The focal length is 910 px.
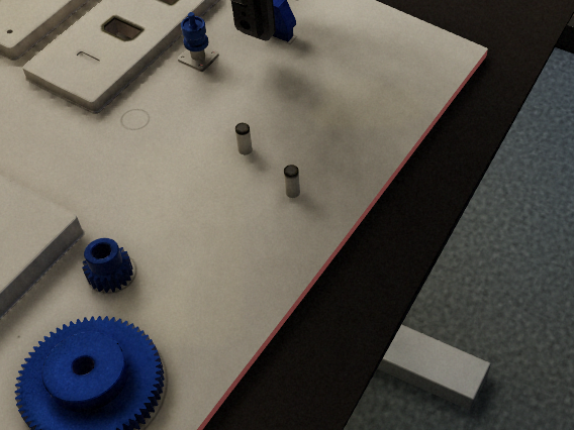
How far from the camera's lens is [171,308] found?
1.472 ft

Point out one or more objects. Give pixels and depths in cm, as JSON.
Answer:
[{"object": "large blue gear", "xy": [73, 385], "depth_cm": 40.5}]

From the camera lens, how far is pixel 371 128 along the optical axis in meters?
0.51

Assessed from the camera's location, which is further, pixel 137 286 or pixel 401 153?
pixel 401 153

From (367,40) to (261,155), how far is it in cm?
10.8

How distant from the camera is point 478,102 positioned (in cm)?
52.9

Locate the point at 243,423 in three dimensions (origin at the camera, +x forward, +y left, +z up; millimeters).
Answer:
(418, 19, -94)

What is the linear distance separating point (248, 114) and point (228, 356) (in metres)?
0.15

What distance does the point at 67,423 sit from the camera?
0.41m

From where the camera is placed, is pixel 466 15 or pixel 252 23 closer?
pixel 252 23

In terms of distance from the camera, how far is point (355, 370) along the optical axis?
0.43m

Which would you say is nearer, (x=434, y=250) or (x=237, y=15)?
(x=434, y=250)

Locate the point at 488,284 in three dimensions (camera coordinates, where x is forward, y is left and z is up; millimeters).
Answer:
(1437, -322, -111)

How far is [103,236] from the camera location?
0.48 m

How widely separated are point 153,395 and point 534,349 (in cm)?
105.3

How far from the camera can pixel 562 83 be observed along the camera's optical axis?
1694 mm

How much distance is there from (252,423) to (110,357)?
0.225 ft

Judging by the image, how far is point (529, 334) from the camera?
137.8 cm
